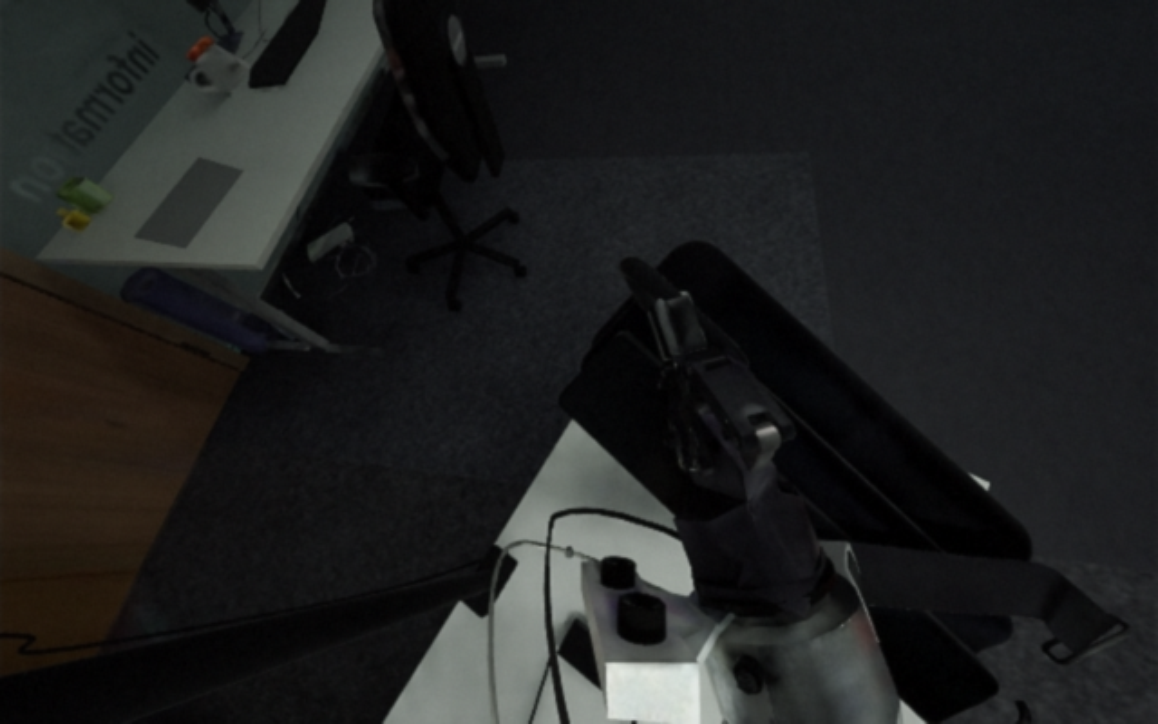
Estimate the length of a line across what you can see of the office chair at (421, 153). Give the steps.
True size: about 49.3 cm
Endpoints: (349, 177), (497, 128)
Size in pixels = sqrt((497 - 349)^2 + (177 - 128)^2) = 156 px
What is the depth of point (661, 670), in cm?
15.2
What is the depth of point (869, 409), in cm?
36.1
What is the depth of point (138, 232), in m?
1.125
